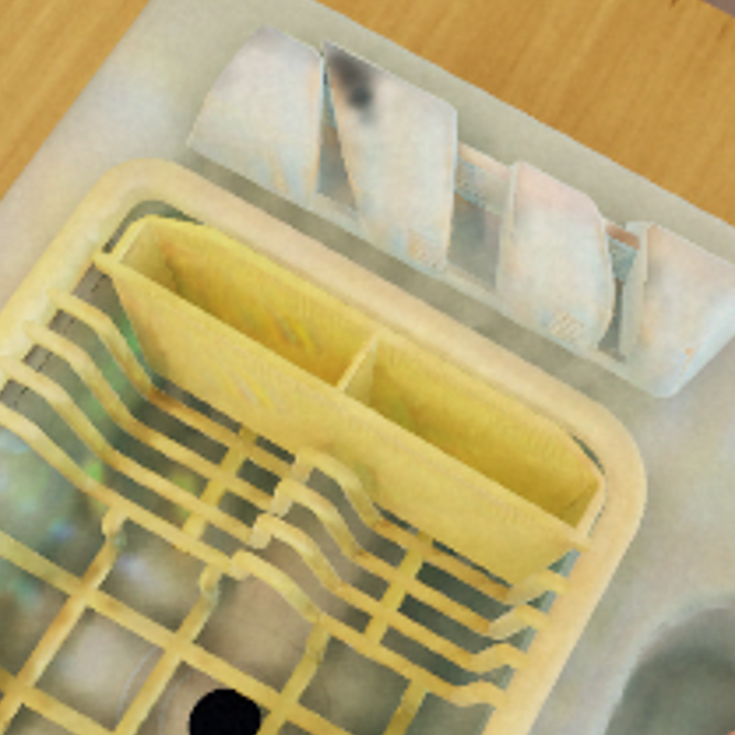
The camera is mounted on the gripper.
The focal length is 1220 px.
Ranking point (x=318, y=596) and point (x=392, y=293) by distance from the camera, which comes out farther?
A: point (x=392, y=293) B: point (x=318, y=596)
B
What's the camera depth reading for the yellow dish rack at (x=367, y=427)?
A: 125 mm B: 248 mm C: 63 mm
B
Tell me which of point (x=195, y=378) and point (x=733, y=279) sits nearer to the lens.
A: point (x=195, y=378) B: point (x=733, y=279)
B
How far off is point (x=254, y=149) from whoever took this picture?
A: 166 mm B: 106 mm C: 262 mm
C
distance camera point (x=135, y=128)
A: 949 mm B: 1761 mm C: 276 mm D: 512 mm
C
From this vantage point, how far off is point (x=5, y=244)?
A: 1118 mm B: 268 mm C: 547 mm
B
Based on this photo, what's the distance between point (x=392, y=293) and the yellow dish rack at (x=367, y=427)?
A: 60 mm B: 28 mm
B
